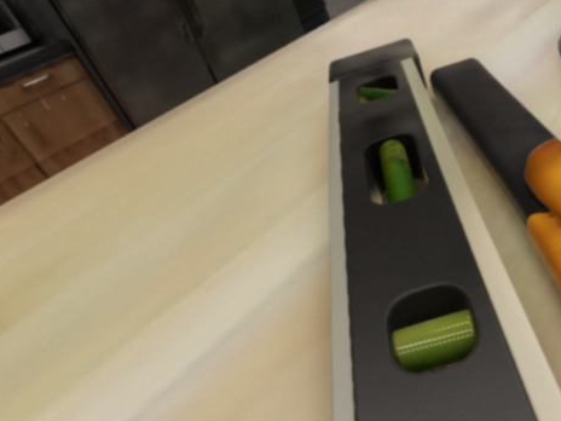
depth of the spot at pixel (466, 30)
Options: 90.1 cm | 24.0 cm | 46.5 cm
24.0 cm

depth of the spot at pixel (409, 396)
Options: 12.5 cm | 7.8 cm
7.8 cm

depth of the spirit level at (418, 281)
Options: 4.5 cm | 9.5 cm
9.5 cm

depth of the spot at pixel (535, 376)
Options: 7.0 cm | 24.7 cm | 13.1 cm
7.0 cm

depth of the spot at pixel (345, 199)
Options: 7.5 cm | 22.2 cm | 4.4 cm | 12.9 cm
12.9 cm

